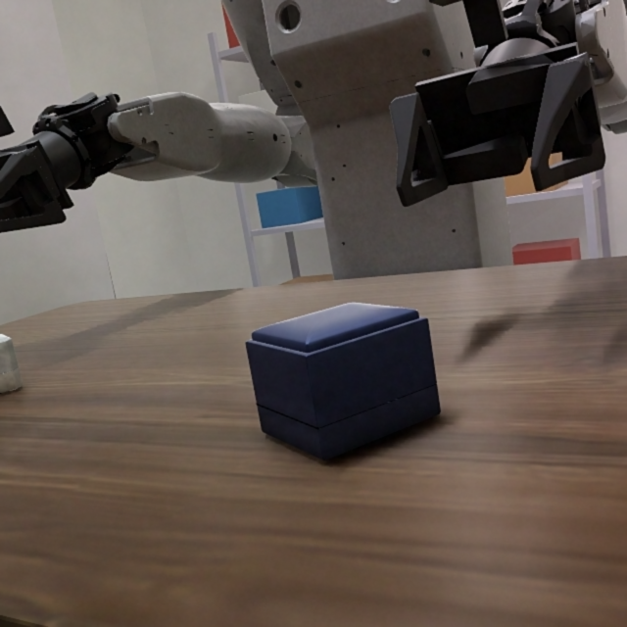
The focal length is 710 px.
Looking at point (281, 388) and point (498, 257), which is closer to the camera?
point (281, 388)

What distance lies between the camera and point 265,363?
0.33 meters

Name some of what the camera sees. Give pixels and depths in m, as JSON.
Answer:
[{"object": "dark blue ring box", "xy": [317, 370], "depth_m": 0.296}]

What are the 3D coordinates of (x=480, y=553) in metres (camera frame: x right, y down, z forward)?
(0.051, 0.073, 0.216)

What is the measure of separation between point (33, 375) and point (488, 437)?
1.342 ft

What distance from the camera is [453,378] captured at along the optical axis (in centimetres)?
38.9

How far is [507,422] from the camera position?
0.31m

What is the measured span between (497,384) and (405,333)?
7.8cm

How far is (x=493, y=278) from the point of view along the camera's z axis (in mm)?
667

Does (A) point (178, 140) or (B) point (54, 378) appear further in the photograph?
(A) point (178, 140)

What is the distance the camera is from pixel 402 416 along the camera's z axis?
0.32m

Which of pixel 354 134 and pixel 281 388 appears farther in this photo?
pixel 354 134

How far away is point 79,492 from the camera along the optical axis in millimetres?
317

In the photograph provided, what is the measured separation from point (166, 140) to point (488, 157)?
1.426 ft

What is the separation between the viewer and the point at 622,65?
0.59 metres

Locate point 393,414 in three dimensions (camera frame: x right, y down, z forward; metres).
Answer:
(0.036, 0.045, 0.319)

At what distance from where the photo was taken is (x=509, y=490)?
252 mm

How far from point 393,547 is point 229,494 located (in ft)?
0.28
